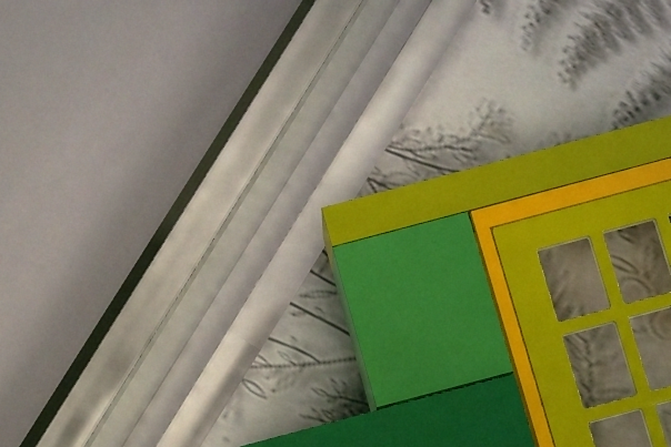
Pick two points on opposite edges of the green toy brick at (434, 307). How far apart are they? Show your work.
Real size ~ 3.3 cm
Edges: (349, 330), (490, 292)
Apparent size = sqrt((490 - 349)**2 + (330 - 292)**2) = 146 px
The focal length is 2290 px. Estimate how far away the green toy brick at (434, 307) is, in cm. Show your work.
Depth = focal length * real size / apparent size = 2290 * 3.3 / 146 = 51.8 cm
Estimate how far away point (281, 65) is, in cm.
60.5
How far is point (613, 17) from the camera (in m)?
0.561
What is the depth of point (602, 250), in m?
0.519
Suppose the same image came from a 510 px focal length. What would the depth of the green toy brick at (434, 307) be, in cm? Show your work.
Depth = focal length * real size / apparent size = 510 * 3.3 / 146 = 11.5 cm
